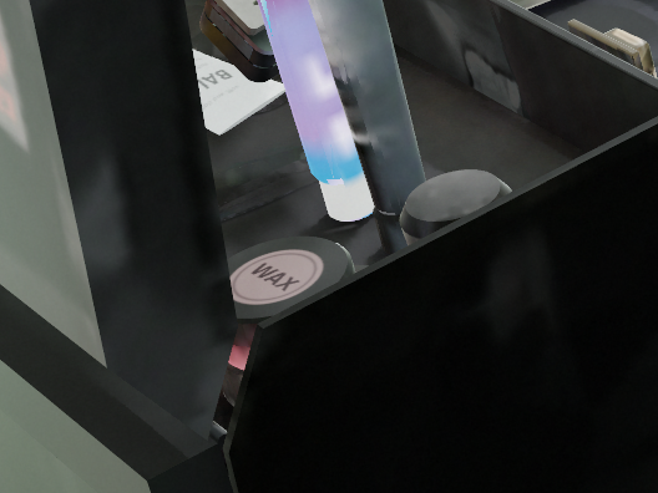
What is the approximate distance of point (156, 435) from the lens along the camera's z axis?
1.586m

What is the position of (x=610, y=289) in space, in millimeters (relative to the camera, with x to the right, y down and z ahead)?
(111, 17, 1629)

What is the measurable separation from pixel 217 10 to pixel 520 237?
0.217 meters

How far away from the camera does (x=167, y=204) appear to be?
151.3 centimetres

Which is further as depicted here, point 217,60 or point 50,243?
point 217,60

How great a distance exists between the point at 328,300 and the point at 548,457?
134mm

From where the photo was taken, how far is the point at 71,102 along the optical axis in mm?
1480

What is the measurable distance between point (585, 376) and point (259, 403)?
14.8 centimetres

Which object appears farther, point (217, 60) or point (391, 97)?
point (217, 60)

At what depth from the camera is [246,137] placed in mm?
1812

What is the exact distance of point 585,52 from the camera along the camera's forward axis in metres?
1.681

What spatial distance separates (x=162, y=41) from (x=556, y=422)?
0.840ft

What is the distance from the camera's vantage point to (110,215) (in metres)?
1.503

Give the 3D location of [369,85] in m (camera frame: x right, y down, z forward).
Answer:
(0.016, -0.065, 1.649)

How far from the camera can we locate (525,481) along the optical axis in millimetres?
1640

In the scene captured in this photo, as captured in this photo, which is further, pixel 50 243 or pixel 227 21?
pixel 227 21

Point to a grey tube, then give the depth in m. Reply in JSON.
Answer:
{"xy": [380, 145], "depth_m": 1.660}

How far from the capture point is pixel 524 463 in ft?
5.369
